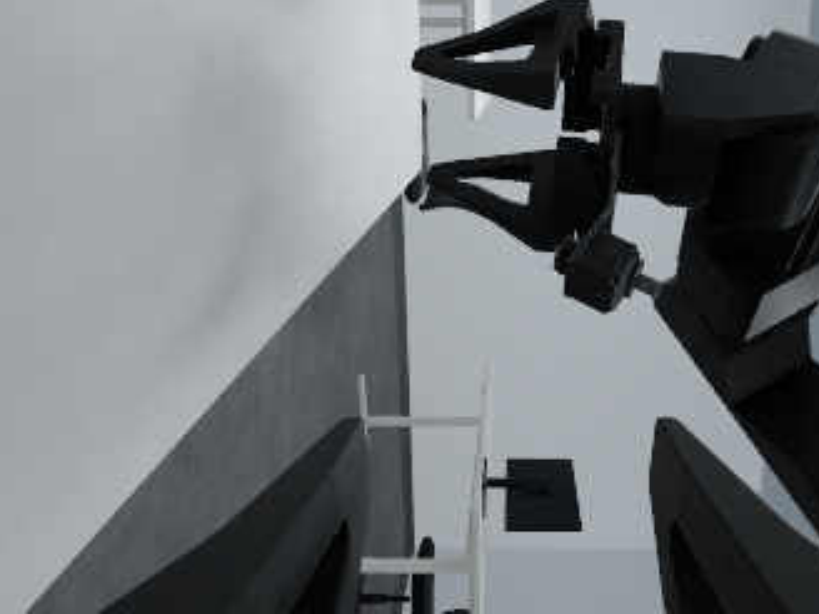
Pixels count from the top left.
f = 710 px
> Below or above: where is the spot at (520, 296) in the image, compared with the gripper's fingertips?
above
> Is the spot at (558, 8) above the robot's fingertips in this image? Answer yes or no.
yes
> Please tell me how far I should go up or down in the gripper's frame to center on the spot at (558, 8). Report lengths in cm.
up by 1.7 cm
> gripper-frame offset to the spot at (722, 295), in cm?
right by 15.0 cm; down by 19.3 cm; forward by 34.4 cm
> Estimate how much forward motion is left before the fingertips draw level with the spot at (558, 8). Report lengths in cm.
about 27.0 cm
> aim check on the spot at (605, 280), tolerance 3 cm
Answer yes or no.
no
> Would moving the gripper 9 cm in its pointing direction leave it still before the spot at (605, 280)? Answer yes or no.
yes
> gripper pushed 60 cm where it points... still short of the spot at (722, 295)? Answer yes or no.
no
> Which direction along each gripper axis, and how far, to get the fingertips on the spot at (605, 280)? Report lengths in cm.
right by 3.8 cm; down by 7.3 cm; forward by 16.9 cm
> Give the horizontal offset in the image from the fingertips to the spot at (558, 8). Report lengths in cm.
right by 2.1 cm
